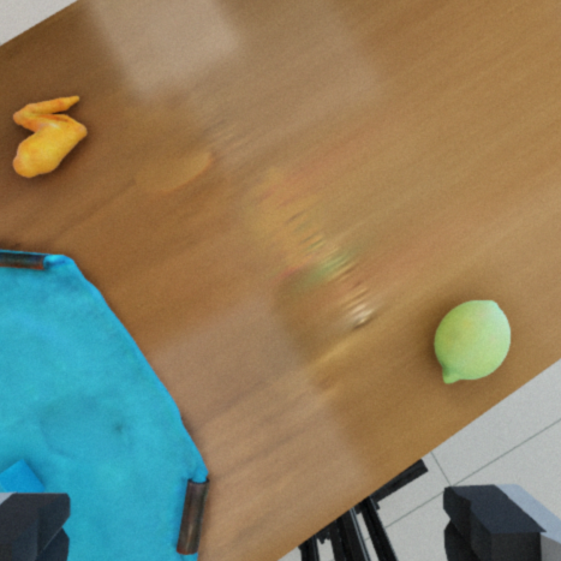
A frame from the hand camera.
- What's the range from the camera to the green lime located at (464, 341)?
- Seen from the camera, the green lime located at (464, 341) lies at a depth of 25.3 centimetres.
- From where the camera is, is the spot at pixel (288, 93) the more distant one compared to the spot at pixel (497, 334)? (Y/N)
- Y
- What's the depth of the orange chicken wing located at (42, 160) in this frame?
- From the lens, the orange chicken wing located at (42, 160) is about 26.9 centimetres away.
- Let me know whether the spot at pixel (317, 375) is farther from the camera than 50 centimetres. (Y/N)
- N
- Give an estimate of the distance between the green lime located at (464, 341) and the orange chicken wing located at (42, 160).
- The Euclidean distance from the green lime located at (464, 341) to the orange chicken wing located at (42, 160) measures 33.0 centimetres.
- how far the spot at pixel (85, 457) from the spot at pixel (288, 93)
- The segment joining the spot at pixel (85, 457) and the spot at pixel (288, 93) has a length of 32.5 centimetres.
- how far apart the spot at pixel (317, 375) and the spot at pixel (306, 117)
- The Euclidean distance from the spot at pixel (317, 375) to the spot at pixel (306, 117) measures 20.8 centimetres.
